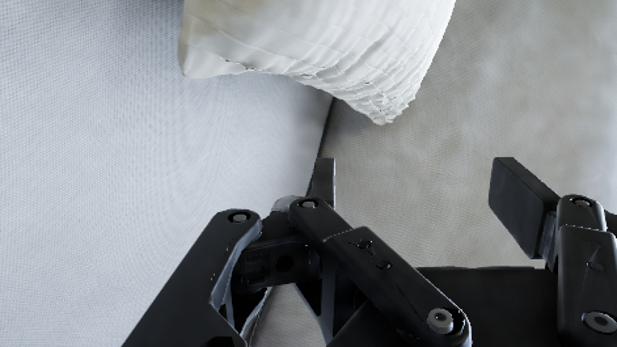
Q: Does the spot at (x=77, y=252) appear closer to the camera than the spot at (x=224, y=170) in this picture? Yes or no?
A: Yes.
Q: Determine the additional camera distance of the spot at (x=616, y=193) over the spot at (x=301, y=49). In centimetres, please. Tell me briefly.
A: 38.4 centimeters farther.
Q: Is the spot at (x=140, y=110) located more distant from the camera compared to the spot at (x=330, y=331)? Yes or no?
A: Yes.
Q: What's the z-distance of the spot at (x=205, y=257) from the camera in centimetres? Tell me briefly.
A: Around 10.0 centimeters.
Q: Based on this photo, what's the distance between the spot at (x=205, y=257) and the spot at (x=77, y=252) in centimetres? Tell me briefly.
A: 16.6 centimeters or so.
